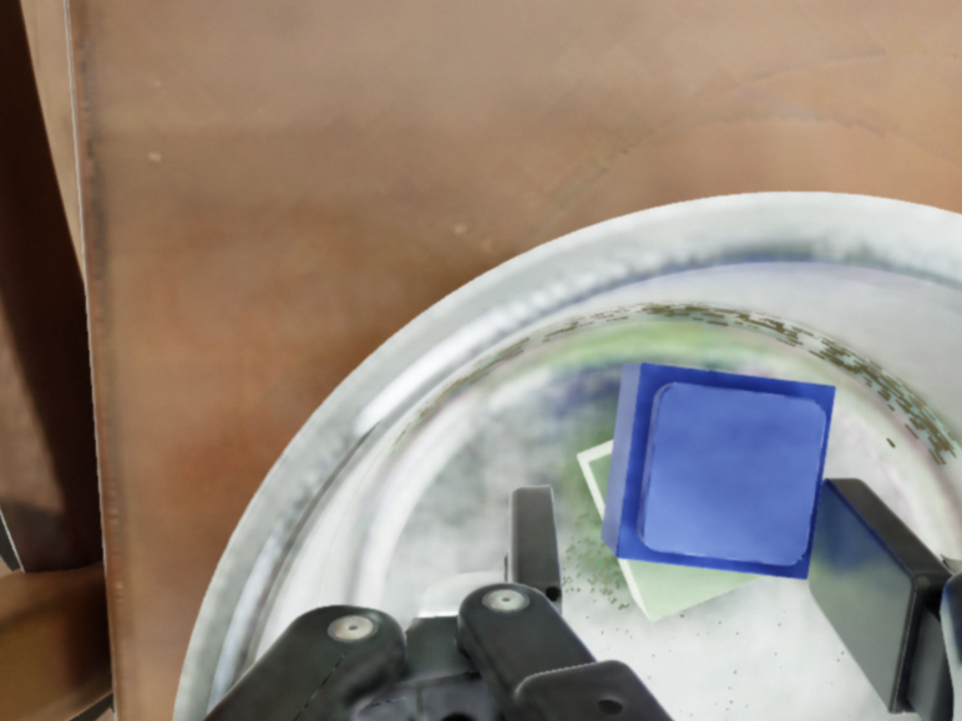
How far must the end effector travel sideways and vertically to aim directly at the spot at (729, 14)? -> 1.4 cm to the right; 8.2 cm up
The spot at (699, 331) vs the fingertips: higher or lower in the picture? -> higher
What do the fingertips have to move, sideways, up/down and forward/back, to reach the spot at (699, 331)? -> 0.8 cm to the right; 2.5 cm up; 3.5 cm forward
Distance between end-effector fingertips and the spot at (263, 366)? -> 8.7 cm
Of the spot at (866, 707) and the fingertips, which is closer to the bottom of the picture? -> the spot at (866, 707)
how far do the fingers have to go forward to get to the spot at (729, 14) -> 5.8 cm
